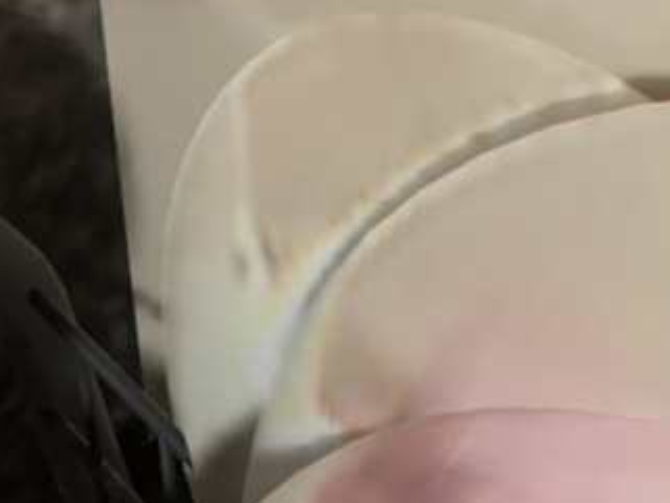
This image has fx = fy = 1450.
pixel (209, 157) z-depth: 9.5 inches.
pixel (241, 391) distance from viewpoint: 9.6 inches.
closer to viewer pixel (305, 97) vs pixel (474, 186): Pixel (474, 186).
